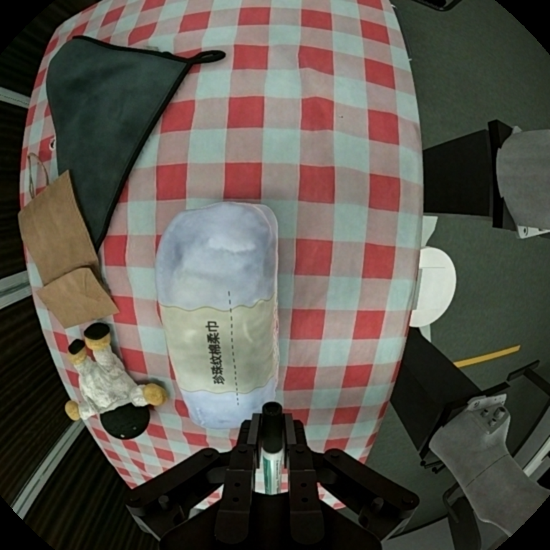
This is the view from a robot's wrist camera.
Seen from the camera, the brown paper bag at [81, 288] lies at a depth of 26.2cm.
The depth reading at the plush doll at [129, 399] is 28.6cm.
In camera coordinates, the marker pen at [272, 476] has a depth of 15.5cm.
